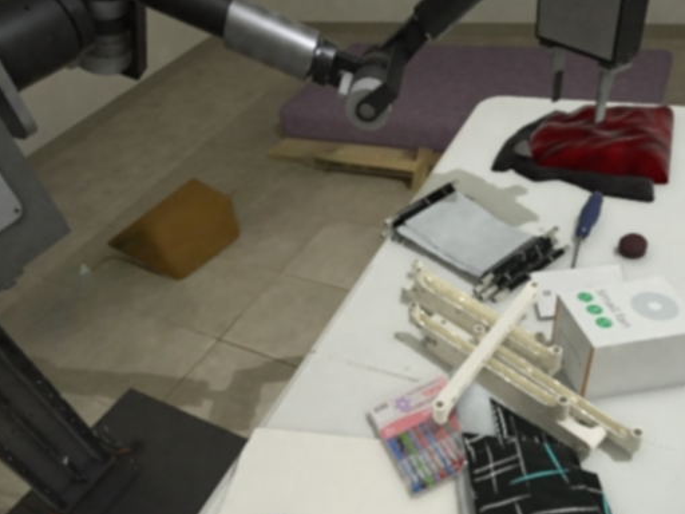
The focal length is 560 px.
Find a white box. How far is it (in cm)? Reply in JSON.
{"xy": [666, 337], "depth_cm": 66.2}
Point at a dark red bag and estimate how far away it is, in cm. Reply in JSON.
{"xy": [628, 146], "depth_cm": 107.4}
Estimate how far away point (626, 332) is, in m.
0.671
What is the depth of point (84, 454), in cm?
119.8
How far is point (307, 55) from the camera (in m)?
0.743
